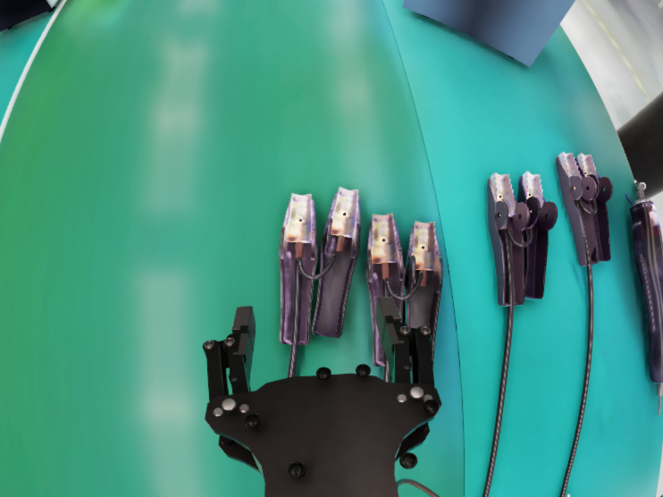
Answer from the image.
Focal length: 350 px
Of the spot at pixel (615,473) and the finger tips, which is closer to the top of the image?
the finger tips
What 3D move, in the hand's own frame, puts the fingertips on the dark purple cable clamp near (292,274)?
left: 1.4 cm, down: 3.2 cm, forward: 8.1 cm
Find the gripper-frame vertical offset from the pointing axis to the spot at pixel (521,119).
up: 8.3 cm
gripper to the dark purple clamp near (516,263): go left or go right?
right
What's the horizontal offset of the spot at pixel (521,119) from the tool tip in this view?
right: 23.4 cm
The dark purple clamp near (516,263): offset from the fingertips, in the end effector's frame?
right: 17.7 cm, down: 2.3 cm, forward: 6.8 cm
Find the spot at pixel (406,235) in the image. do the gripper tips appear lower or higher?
lower
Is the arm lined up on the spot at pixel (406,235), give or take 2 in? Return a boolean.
false
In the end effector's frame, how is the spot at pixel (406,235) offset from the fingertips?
right: 8.1 cm, down: 1.1 cm, forward: 10.2 cm
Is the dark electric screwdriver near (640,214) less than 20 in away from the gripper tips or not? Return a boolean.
true
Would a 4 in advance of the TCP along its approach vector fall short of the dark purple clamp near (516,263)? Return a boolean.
false
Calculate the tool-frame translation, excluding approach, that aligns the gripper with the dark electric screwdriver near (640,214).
right: 35.7 cm, up: 2.0 cm
